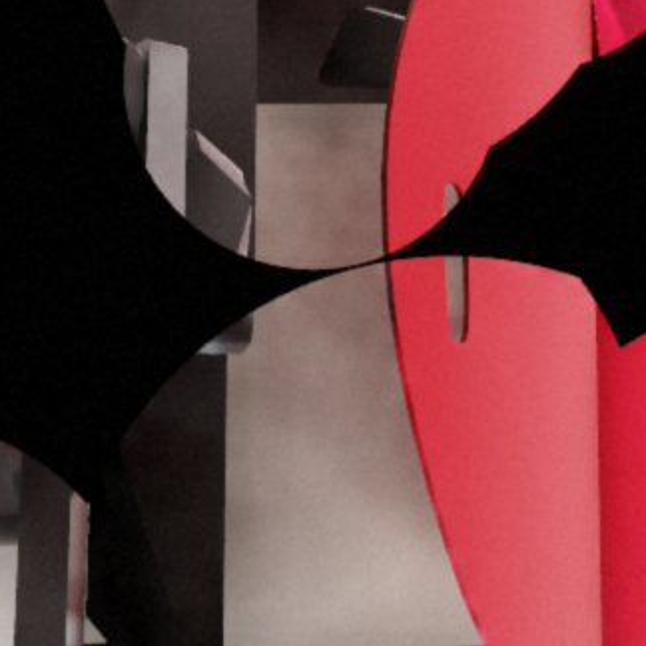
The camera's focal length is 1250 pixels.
(1) Give me the depth of pixel 200,605. A rough figure will do.
Solution: about 20 centimetres
(2) Distance of pixel 20,581 from the lens? A rough figure will do.
Solution: about 15 centimetres
(3) Which sits further from the lens, pixel 322,12 or pixel 198,176?
Solution: pixel 322,12
(4) How far away does pixel 485,2 sit from the point where this was shot? A rough figure will do.
Solution: about 13 centimetres
(5) closer to camera: pixel 631,449 or pixel 276,92?
Solution: pixel 631,449
(6) Pixel 631,449 and pixel 198,176: distance? A rough figure will do.
Solution: about 7 centimetres
